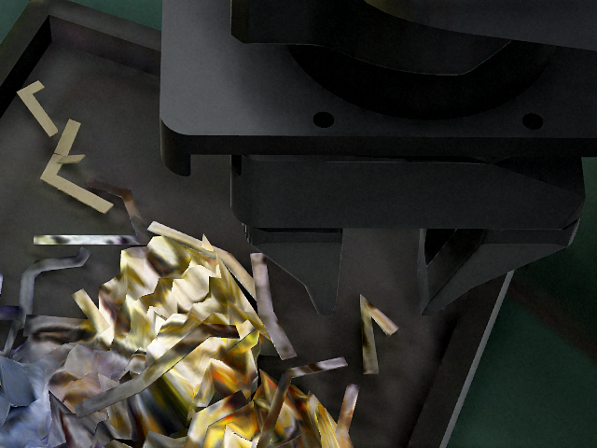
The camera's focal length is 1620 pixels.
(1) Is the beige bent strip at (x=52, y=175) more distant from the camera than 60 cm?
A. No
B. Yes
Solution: A. No
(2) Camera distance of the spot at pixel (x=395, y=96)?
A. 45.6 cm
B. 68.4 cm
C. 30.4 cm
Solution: C. 30.4 cm
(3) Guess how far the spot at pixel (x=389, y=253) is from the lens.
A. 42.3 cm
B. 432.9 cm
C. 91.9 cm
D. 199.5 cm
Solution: A. 42.3 cm
